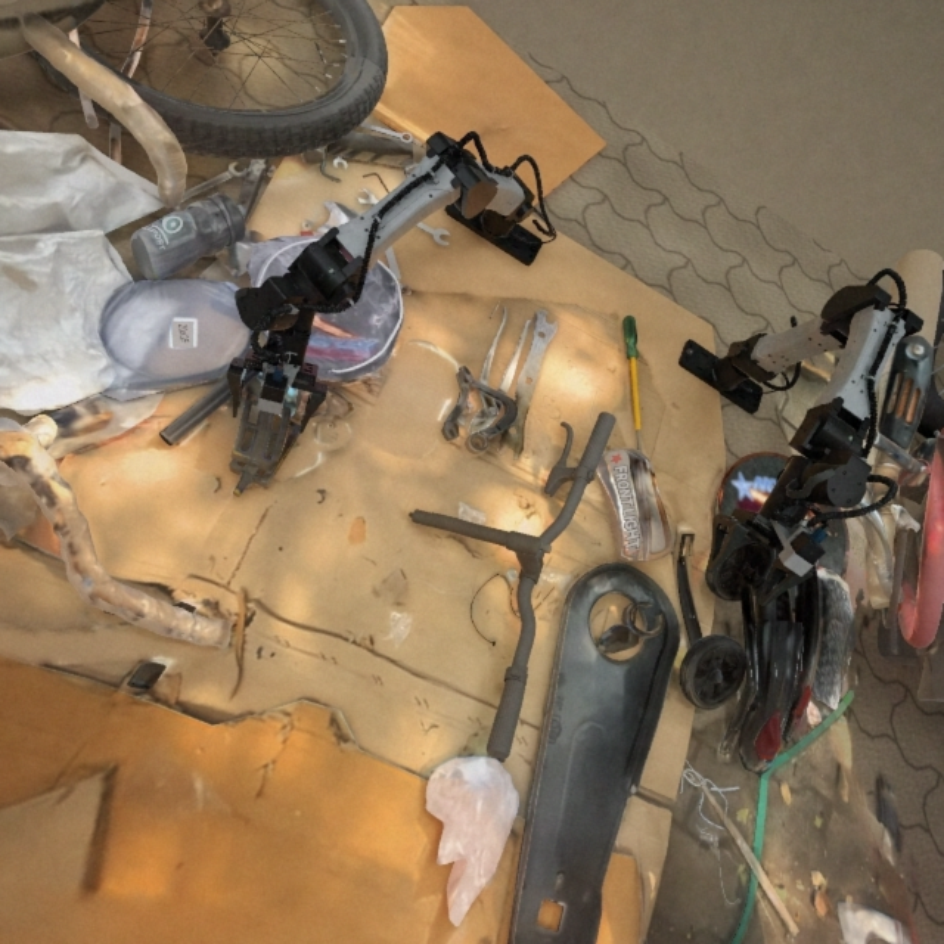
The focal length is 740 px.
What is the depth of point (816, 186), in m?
1.888
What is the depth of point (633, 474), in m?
1.333
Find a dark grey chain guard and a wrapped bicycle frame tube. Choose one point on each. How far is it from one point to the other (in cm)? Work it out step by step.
Dark grey chain guard: pixel (587, 810), depth ~ 112.4 cm
Wrapped bicycle frame tube: pixel (34, 457), depth ~ 89.4 cm
Difference across the image ~ 88.3 cm
Depth difference = 112.4 - 89.4 = 23.0 cm
Distance = sqrt(difference across the image**2 + depth difference**2) = sqrt(88.3**2 + 23.0**2) = 91.2 cm
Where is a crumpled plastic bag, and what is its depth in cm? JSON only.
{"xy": [477, 797], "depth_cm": 104.8}
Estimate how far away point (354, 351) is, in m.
1.204
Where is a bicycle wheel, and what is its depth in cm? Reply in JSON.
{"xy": [365, 74], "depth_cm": 131.7}
